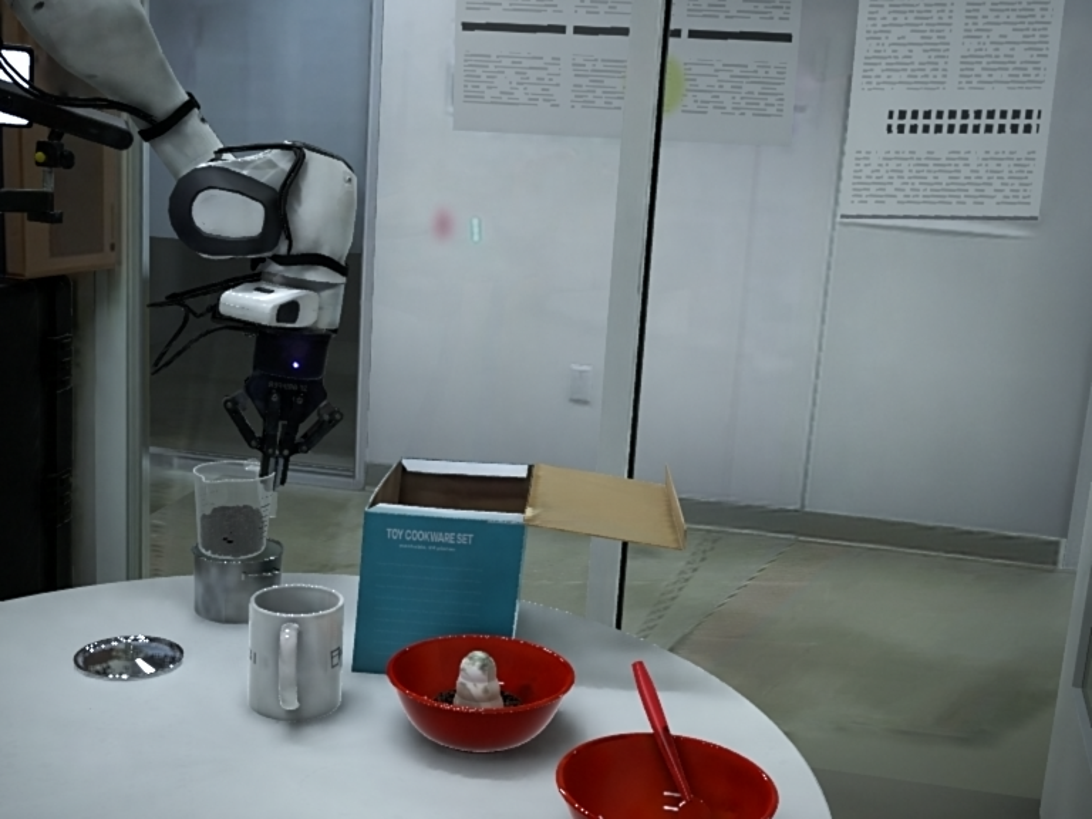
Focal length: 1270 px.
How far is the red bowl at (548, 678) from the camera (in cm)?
105.1
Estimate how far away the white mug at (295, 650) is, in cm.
115.8
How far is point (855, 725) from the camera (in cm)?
285.8
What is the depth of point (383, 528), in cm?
117.4
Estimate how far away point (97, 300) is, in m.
2.692
